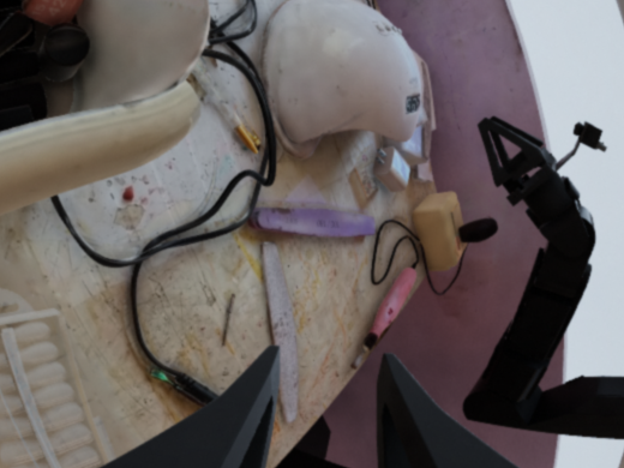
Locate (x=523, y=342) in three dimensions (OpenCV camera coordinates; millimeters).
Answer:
(291, 159, 452)

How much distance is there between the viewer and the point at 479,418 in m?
0.532

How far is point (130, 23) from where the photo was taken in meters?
0.151

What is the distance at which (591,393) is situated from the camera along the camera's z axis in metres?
0.408

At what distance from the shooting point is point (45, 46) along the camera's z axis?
152 mm

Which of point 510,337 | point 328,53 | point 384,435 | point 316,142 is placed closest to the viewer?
point 384,435

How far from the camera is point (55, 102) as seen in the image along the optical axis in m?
0.182

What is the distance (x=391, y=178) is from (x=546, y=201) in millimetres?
191

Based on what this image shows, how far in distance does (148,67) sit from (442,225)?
0.439 metres

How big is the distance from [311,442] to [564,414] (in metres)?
0.731

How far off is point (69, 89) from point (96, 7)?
0.055 meters

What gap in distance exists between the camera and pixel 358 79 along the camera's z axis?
0.299 m

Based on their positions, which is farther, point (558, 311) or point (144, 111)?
point (558, 311)

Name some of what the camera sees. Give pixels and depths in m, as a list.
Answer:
- white uv nail lamp (342, 76): 0.297 m
- white plug adapter (385, 172): 0.434 m

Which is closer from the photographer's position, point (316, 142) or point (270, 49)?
point (270, 49)

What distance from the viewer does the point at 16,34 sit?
0.139 m

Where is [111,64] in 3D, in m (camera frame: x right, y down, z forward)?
(-0.110, -0.089, 0.169)

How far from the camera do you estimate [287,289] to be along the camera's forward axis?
0.324m
